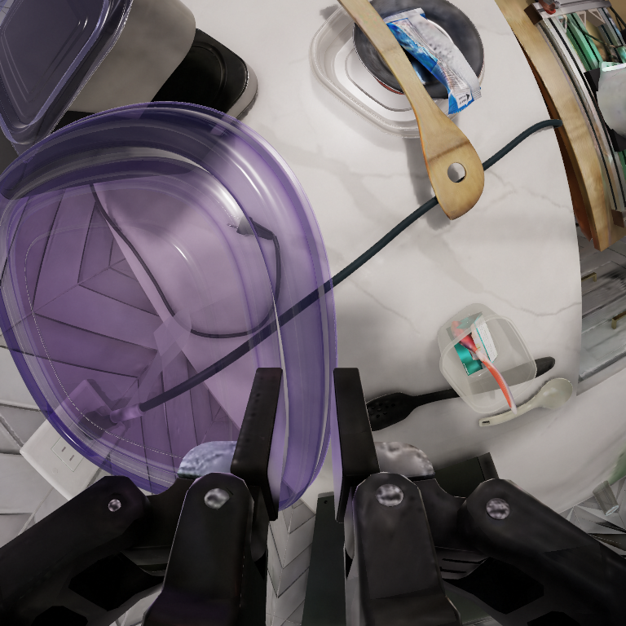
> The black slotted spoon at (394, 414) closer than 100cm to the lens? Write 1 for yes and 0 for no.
1
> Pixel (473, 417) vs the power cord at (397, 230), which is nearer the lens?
The power cord at (397, 230)
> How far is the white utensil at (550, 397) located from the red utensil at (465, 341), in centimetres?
About 26cm
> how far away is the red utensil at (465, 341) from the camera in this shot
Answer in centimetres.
About 38cm
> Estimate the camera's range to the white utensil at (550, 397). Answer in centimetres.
About 43cm
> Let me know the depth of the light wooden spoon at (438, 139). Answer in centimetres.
About 24cm
